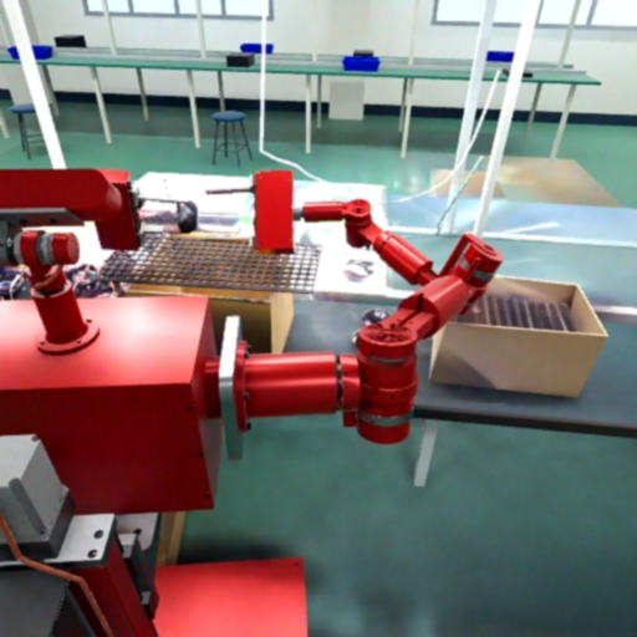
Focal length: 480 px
the spot at (600,458) range from camera: 1.92 metres
nearest pick (the spot at (595,274), the brown cardboard box @ (535,350)): the brown cardboard box @ (535,350)
closer to viewer the spot at (327,301) vs the spot at (188,355): the spot at (188,355)
farther one between the spot at (620,306) and the spot at (409,446): the spot at (409,446)
camera depth of the spot at (571,396): 1.08 metres
distance from the spot at (620,306) to the brown cardboard box @ (535,350): 0.50 metres
